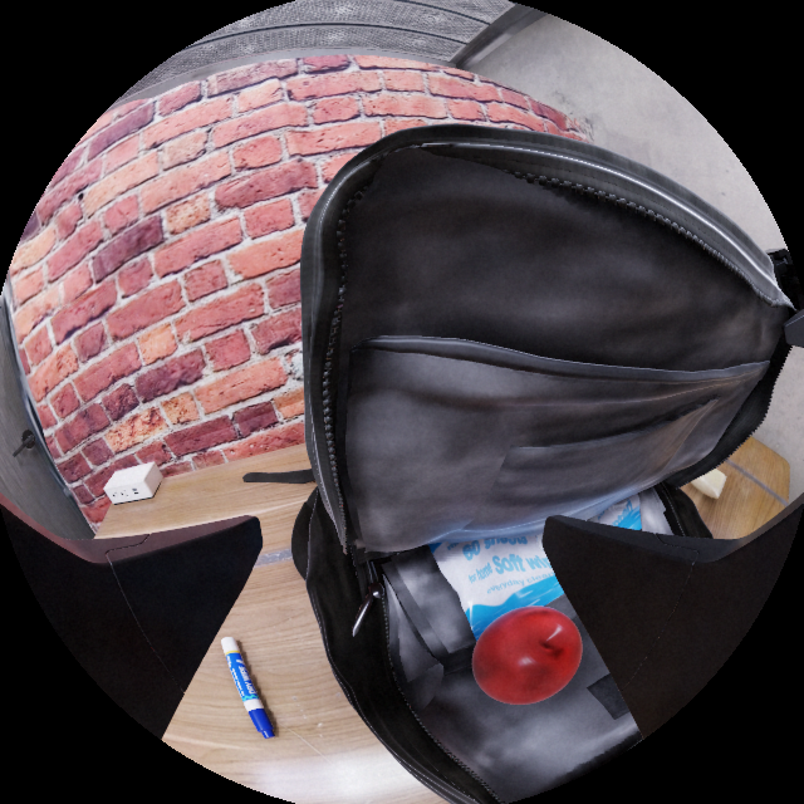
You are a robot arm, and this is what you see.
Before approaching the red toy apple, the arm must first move 88 mm to the right and 114 mm down.
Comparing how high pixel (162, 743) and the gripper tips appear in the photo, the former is lower.
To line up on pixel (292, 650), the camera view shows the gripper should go down.
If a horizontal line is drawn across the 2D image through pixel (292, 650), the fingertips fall above it.
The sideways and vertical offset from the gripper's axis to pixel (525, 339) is 36 mm to the right and 58 mm up.
